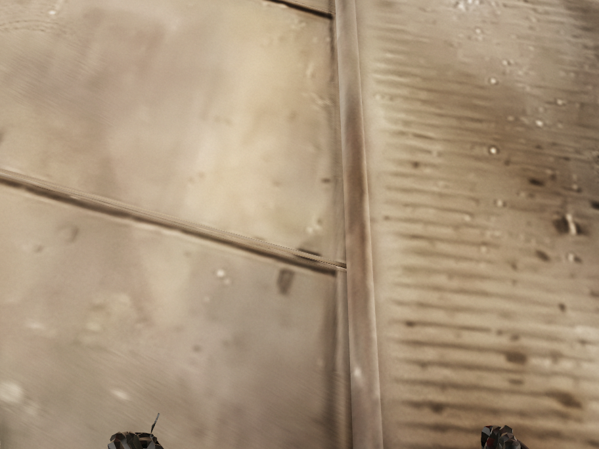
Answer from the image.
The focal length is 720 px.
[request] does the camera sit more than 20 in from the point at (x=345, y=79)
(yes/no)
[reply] no
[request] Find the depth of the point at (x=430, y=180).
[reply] 11.2 in
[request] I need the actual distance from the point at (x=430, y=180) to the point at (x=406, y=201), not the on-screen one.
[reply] 0.6 in
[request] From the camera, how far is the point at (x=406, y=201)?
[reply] 10.8 in
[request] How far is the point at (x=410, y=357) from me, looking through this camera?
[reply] 9.4 in
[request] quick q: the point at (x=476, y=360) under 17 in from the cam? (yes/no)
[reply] yes
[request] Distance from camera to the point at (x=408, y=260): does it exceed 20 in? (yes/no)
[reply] no
